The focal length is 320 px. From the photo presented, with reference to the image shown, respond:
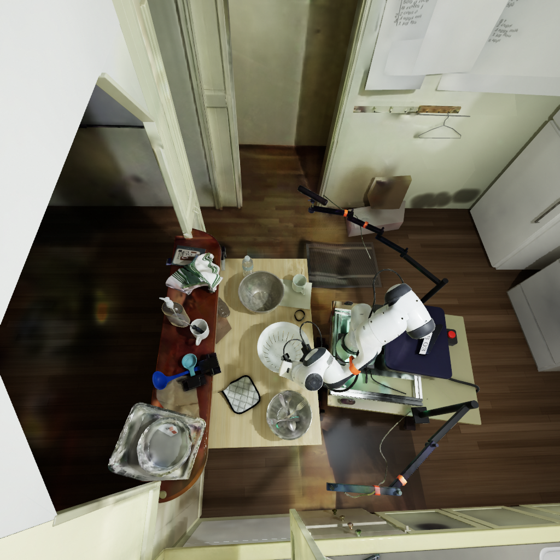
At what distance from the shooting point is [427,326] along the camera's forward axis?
113.0cm

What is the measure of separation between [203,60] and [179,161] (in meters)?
0.968

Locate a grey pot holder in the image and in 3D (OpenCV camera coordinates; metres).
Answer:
[245,392], at (-0.175, 0.578, 1.621)

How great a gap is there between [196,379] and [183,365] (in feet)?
0.341

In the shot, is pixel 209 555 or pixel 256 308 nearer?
pixel 209 555

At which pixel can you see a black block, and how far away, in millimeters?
(214, 366), 1483 millimeters

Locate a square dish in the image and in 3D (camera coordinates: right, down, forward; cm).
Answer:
[165,450], at (-48.6, 72.6, 134.9)

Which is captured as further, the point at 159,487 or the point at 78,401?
the point at 78,401

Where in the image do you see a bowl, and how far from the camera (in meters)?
[269, 301], 1.871 meters

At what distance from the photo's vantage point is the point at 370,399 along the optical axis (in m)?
1.686

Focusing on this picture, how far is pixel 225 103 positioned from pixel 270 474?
8.905 feet

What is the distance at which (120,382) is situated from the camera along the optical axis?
2487mm

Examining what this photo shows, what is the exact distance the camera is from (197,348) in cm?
156.4

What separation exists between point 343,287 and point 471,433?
59.66 inches

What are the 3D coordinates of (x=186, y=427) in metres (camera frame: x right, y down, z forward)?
(-0.398, 0.632, 1.352)

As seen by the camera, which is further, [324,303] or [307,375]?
[324,303]

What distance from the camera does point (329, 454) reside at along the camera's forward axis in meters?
2.332

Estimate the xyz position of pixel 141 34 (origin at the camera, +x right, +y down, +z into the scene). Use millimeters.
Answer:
(-484, -860, 1111)

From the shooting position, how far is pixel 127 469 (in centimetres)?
127.5

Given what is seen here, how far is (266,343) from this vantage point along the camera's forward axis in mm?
1701

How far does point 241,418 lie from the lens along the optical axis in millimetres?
1573

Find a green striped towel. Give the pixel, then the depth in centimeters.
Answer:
(191, 277), 157.1 centimeters
